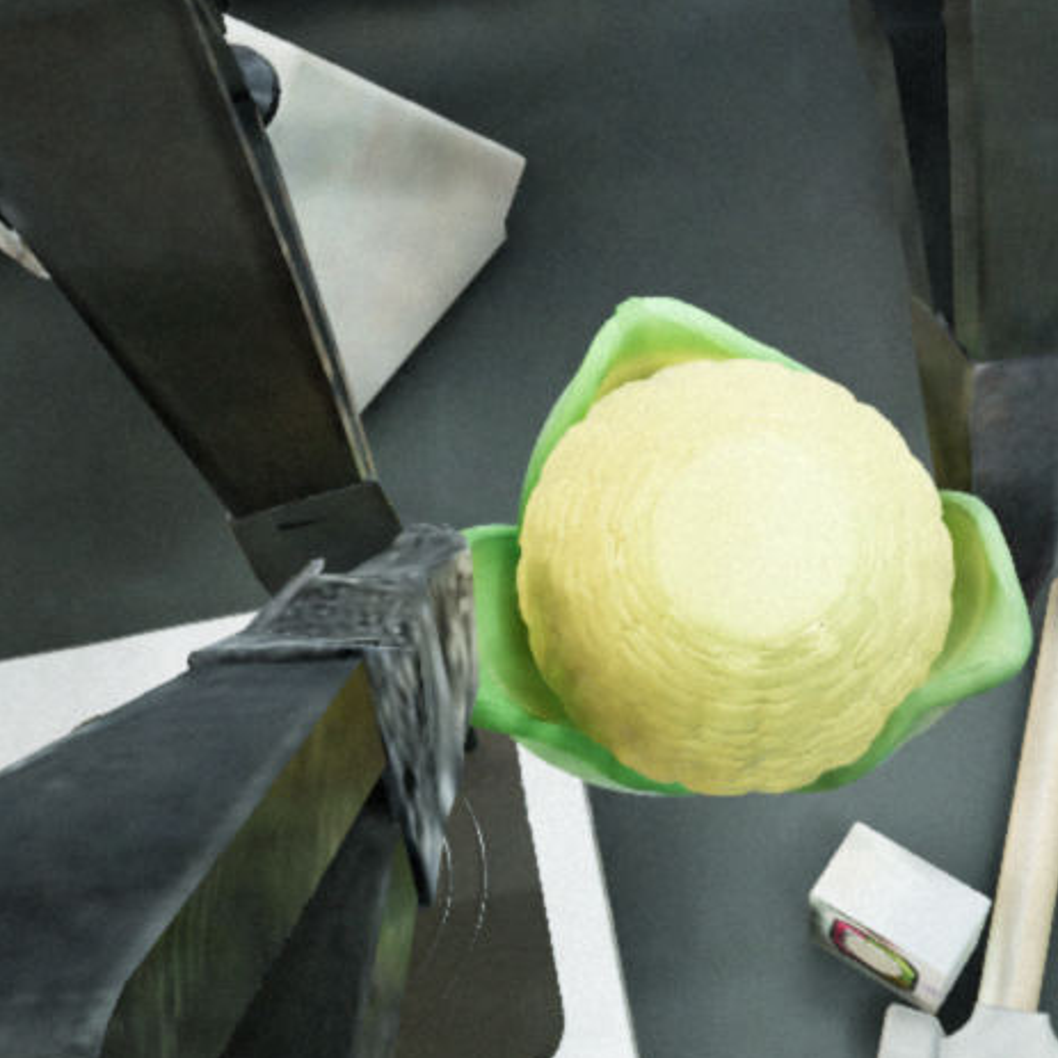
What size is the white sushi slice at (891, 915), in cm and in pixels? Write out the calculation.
Actual size ≈ 4.2 cm
Edge pixels: (822, 874), (966, 960)
Size in the image = √((966 - 822)² + (960 - 874)²) = 168 px
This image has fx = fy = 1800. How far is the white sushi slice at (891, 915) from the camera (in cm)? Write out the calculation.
Depth = focal length · actual size / size in the image = 1800 · 4.2 / 168 = 45.0 cm
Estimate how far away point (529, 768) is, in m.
0.445
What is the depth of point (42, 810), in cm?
9.5
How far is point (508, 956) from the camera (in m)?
0.422
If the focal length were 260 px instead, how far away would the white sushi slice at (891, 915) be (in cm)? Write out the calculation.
Depth = focal length · actual size / size in the image = 260 · 4.2 / 168 = 6.5 cm
